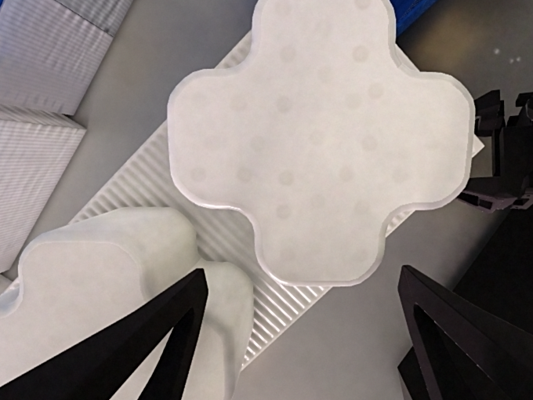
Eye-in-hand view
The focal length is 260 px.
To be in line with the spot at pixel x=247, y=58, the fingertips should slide 2.2 centimeters to the left.
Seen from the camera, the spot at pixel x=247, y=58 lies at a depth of 10.5 centimeters.
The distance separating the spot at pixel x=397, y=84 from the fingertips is 8.9 centimeters.
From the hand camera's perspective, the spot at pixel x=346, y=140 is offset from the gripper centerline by 5.3 centimeters up.
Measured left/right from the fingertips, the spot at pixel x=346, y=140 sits 1.8 centimeters to the right.
